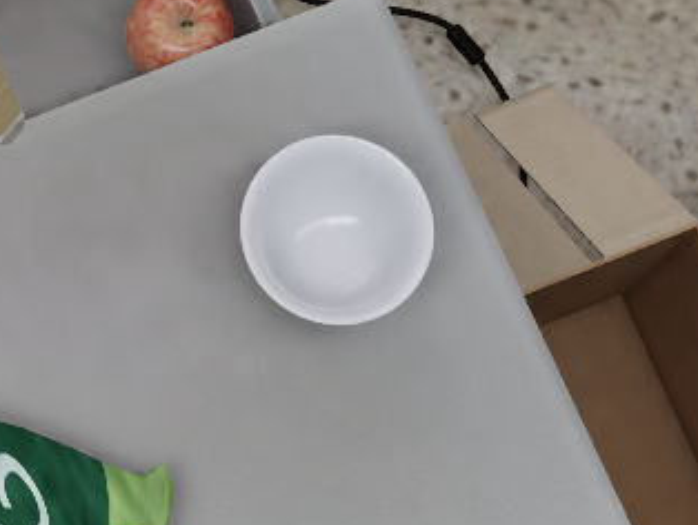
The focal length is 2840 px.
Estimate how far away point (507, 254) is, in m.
2.404
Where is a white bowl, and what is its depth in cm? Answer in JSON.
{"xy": [363, 250], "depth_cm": 183.5}
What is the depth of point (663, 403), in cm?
265.6
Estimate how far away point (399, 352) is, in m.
1.833
